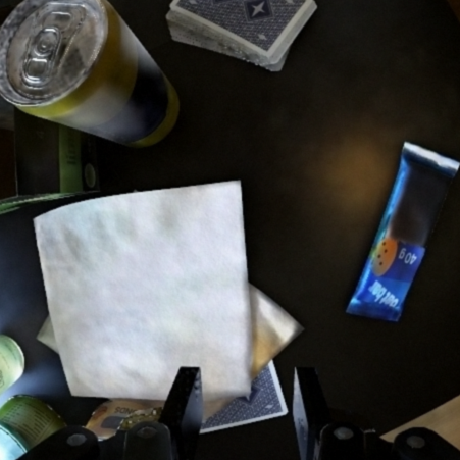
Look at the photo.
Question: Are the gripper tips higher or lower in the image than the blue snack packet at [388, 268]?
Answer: lower

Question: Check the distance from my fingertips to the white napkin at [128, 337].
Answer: approximately 176 mm

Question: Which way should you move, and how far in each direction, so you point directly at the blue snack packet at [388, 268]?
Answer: right by 102 mm, up by 16 mm

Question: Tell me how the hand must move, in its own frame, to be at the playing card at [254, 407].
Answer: right by 3 mm, down by 109 mm, forward by 145 mm

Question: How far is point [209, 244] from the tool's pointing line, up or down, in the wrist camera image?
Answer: up by 32 mm

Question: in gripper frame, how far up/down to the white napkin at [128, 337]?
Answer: down by 42 mm

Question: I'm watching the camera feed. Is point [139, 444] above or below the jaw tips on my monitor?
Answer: below

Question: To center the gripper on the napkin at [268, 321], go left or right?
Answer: right

